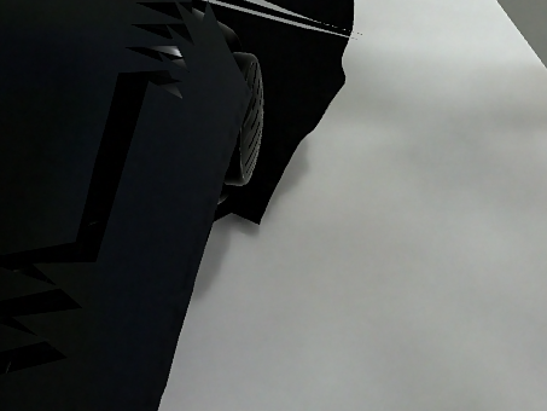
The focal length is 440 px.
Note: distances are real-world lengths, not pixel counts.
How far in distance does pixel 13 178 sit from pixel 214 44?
71 millimetres

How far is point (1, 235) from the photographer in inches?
2.85

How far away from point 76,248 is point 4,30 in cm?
5.3

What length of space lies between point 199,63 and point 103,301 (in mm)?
69

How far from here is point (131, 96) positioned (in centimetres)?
13.2

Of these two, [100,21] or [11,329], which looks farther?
[100,21]

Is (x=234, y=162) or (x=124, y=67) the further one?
(x=234, y=162)

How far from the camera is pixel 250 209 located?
0.211 m

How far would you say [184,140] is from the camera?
11.1 centimetres

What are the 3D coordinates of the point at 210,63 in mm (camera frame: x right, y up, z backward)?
(-17, 40, -127)

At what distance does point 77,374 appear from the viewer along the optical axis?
0.242ft

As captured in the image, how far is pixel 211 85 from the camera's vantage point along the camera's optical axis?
0.417 ft

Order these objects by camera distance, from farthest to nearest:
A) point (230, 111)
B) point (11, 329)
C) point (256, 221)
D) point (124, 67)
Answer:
point (256, 221) → point (230, 111) → point (124, 67) → point (11, 329)

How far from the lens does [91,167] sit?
0.084 m

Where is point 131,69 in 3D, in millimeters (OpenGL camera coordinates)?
(-31, 30, -100)

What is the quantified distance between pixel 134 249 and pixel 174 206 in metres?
0.017

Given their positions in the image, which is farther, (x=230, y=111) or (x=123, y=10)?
(x=230, y=111)

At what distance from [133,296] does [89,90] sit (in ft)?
0.141

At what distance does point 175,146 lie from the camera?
0.352 ft

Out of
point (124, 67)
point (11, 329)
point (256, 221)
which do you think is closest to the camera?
point (11, 329)

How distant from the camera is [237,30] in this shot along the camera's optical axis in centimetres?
22.3

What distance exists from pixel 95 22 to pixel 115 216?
4.9cm

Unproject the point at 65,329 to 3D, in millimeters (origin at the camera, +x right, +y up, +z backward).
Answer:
(-34, -20, -72)
